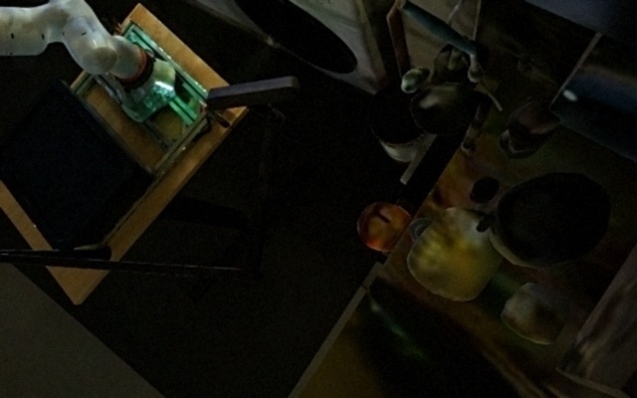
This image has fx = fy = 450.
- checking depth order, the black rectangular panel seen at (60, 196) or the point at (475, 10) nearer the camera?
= point at (475, 10)
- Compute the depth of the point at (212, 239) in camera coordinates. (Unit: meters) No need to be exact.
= 2.3
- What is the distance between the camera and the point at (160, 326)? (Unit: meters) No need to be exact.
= 2.4
